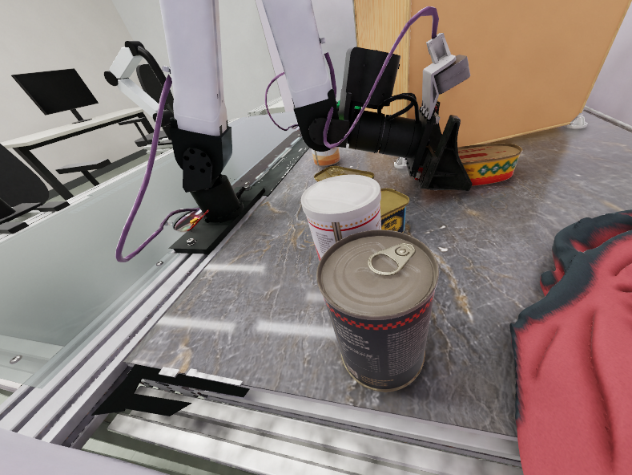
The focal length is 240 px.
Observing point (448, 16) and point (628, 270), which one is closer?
point (628, 270)

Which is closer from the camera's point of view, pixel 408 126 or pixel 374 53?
pixel 374 53

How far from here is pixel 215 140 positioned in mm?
356

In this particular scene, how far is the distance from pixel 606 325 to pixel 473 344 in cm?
8.8

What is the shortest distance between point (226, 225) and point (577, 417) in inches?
17.33

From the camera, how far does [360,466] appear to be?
17.4 centimetres

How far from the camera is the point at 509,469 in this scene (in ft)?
0.46

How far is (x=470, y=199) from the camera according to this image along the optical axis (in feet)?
1.13

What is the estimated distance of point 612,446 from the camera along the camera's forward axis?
0.332 feet

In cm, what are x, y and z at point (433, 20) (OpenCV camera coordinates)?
(14.8, -26.1, 29.2)

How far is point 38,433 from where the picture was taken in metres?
0.22

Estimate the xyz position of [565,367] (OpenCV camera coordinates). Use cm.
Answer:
(16.6, 8.7, 13.1)

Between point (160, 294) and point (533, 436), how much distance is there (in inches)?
15.34

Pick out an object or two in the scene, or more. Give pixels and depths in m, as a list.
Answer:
- black canned food [353, 272]: 0.148 m

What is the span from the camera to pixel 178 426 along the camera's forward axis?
23.7 centimetres

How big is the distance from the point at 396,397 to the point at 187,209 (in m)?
0.49

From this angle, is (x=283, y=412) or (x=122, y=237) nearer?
(x=283, y=412)

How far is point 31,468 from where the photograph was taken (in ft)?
0.24
